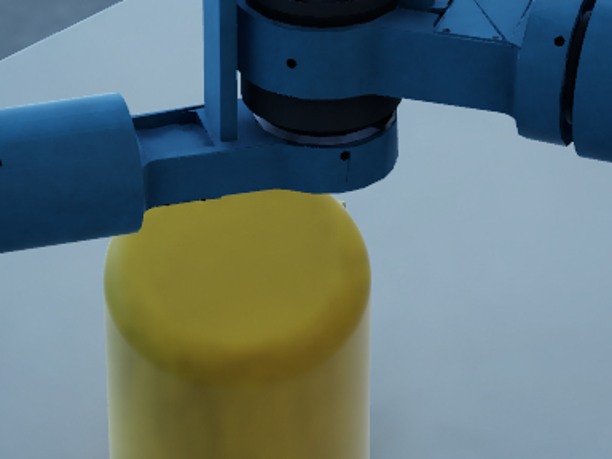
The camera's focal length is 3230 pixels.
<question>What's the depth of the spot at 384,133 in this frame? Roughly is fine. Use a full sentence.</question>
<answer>As far as I can tell, the spot at 384,133 is 1.5 m from the camera.</answer>
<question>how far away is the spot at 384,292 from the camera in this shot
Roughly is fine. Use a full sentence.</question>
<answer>The z-distance from the camera to the spot at 384,292 is 2.0 m.</answer>
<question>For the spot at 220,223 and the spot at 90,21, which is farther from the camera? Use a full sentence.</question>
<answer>Depth comparison of the spot at 220,223 and the spot at 90,21: the farther is the spot at 90,21.</answer>
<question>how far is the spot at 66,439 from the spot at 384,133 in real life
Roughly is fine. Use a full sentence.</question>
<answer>The actual distance between the spot at 384,133 and the spot at 66,439 is close to 0.4 m.</answer>
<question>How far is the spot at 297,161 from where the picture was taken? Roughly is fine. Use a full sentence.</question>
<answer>The spot at 297,161 is at a depth of 1.5 m.</answer>
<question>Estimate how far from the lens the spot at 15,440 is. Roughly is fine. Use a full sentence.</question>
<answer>The spot at 15,440 is at a depth of 1.9 m.</answer>
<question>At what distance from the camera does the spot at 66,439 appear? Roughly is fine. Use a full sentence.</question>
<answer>The depth of the spot at 66,439 is 1.9 m.</answer>
